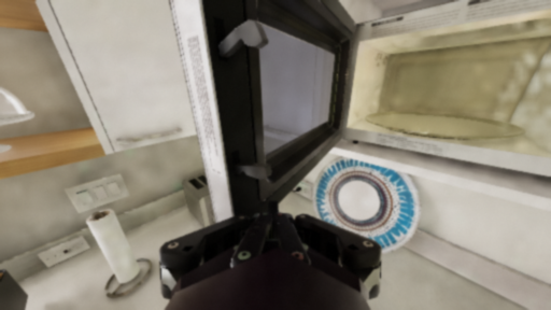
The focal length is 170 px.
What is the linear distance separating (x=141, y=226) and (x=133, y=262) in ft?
1.004

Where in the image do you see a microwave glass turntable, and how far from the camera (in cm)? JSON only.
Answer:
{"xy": [486, 126], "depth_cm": 39.5}

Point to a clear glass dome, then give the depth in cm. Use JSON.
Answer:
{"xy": [5, 121], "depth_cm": 38.8}

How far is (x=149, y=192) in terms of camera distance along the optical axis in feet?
2.888

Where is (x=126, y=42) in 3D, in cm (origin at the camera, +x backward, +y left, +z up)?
(-46.3, 41.3, 31.2)

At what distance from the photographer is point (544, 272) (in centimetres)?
49.9

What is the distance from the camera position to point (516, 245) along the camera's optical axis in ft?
1.711

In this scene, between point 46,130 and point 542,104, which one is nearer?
point 542,104

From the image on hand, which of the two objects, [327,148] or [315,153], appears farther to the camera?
[327,148]

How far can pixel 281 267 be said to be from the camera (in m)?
0.044

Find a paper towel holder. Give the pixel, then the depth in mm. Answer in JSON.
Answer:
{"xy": [117, 295], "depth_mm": 579}

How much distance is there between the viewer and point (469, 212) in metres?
0.573

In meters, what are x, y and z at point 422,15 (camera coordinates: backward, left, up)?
(-0.295, -0.260, 0.246)

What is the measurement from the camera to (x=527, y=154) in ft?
0.865

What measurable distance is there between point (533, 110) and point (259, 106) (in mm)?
633

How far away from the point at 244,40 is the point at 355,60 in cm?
38.6

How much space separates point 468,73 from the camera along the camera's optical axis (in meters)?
0.473

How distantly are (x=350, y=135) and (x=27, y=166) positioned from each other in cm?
79.6

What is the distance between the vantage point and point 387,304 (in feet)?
1.802

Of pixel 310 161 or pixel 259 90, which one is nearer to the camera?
pixel 259 90
